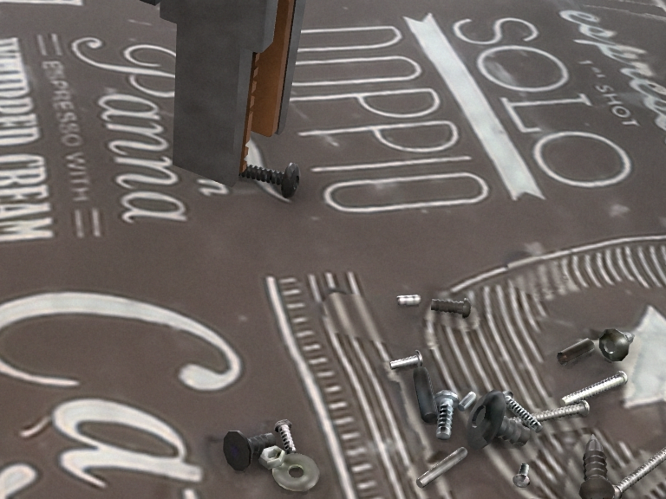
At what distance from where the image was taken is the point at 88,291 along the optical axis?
30.2 cm

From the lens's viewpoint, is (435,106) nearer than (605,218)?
No

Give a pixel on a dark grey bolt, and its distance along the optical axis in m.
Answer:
[484, 411], 0.277 m

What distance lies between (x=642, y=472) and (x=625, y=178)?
0.360 feet

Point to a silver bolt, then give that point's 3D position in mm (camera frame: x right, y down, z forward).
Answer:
(445, 398), at (25, 33, 283)

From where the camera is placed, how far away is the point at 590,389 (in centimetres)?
29.3

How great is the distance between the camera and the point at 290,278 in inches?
12.35

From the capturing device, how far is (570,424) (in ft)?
0.944

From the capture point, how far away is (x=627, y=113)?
15.18 inches

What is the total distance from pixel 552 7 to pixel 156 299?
7.66 inches

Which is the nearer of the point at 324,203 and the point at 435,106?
the point at 324,203

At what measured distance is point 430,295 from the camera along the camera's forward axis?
31.5 cm

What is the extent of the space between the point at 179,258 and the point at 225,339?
29mm

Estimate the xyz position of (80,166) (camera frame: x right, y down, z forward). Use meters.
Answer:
(-0.067, -0.022, 0.337)

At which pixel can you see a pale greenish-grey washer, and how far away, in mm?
[305,482], 264 mm

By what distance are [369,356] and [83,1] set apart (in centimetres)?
16.8

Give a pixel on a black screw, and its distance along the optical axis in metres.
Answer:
[290, 188], 0.332 metres

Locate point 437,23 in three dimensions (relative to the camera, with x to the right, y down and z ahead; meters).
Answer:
(0.034, -0.073, 0.412)

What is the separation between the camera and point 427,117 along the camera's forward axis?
1.221 ft

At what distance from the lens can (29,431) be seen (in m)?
0.269

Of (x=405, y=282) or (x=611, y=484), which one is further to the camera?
(x=405, y=282)
